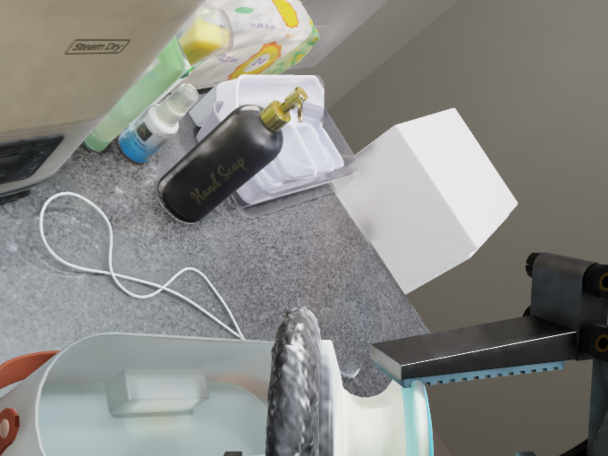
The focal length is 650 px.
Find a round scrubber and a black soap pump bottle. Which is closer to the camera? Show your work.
Round scrubber: pixel (331, 455), depth ≈ 17.7 cm
Black soap pump bottle: pixel (220, 164), depth ≈ 70.9 cm
Comparison: 17.7 < 70.9
Answer: round scrubber
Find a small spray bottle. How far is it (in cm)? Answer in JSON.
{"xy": [165, 126], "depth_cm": 73.1}
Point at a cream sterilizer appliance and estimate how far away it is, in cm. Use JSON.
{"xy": [13, 168], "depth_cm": 54.7}
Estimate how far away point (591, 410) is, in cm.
24.9
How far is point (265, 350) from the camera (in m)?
0.395
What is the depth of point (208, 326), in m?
0.723
